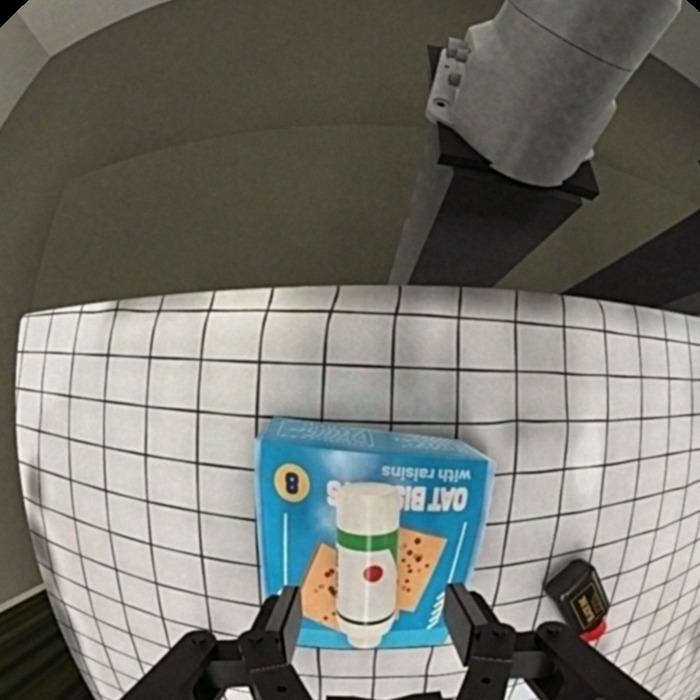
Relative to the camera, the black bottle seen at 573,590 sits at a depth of 17.4 cm.
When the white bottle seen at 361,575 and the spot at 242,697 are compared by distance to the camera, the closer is the white bottle seen at 361,575.
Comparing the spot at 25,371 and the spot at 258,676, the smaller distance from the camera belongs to the spot at 258,676.
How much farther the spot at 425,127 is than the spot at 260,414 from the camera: 87.7 cm.
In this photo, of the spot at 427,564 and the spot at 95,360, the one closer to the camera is the spot at 427,564.
